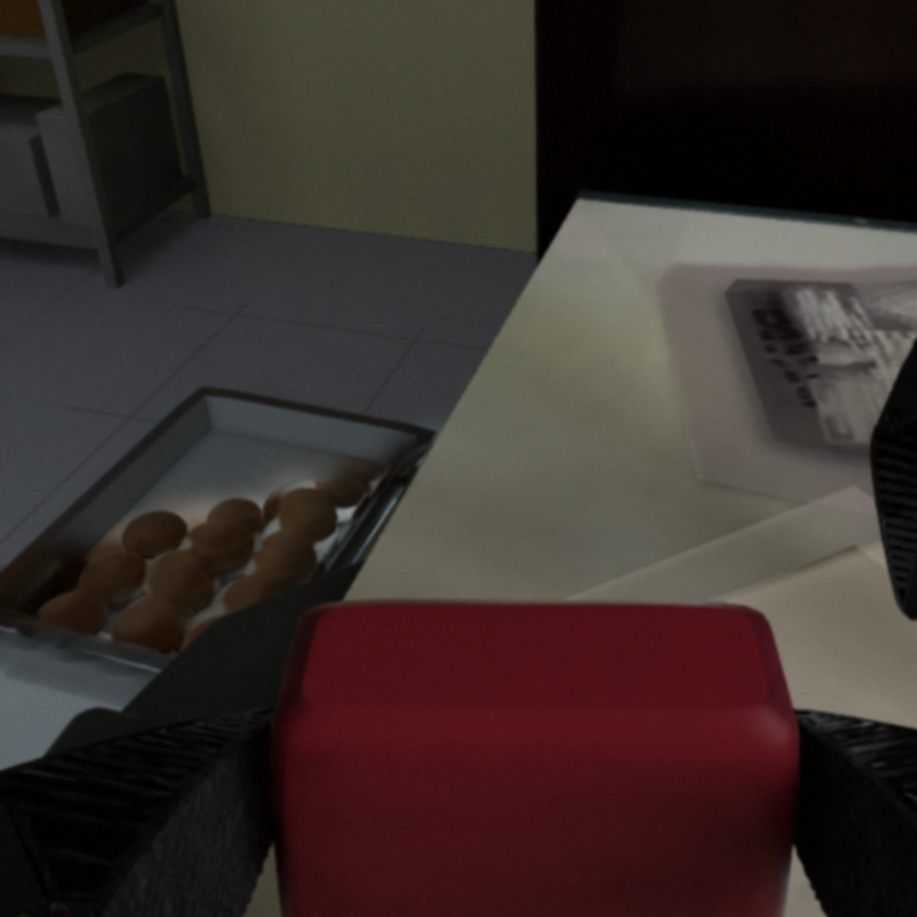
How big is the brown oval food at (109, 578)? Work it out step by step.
Actual span: about 8.6 cm
Edge pixels: (80, 578), (140, 578)
Span in pixels = 140 - 80 = 60 px
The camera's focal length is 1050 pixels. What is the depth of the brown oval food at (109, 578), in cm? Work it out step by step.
Depth = focal length * actual span / span in pixels = 1050 * 8.6 / 60 = 150.5 cm
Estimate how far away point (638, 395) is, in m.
0.410
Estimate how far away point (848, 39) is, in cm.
55.7
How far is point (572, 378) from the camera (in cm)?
42.1
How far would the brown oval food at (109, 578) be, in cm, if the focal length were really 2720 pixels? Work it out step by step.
Depth = focal length * actual span / span in pixels = 2720 * 8.6 / 60 = 389.9 cm
